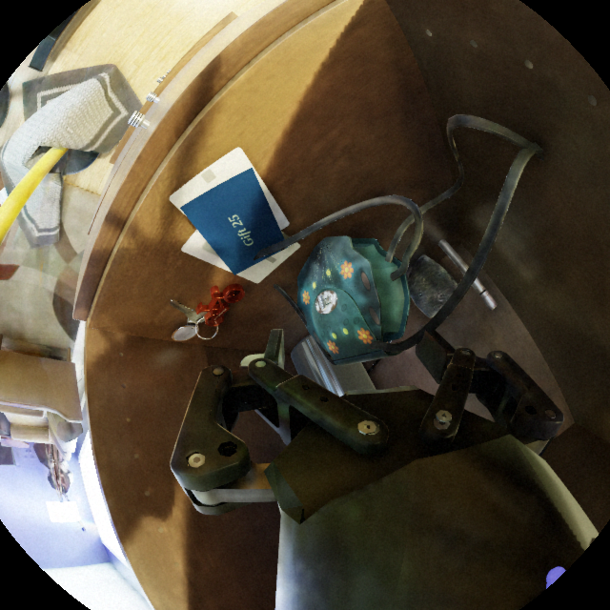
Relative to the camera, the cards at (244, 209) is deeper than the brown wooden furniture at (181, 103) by 64 mm.
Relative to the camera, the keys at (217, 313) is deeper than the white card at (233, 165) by 104 mm.
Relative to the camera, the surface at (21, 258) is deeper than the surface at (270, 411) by 692 mm.
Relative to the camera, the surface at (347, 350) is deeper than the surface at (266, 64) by 125 mm.
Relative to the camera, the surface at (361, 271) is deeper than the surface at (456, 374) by 93 mm.
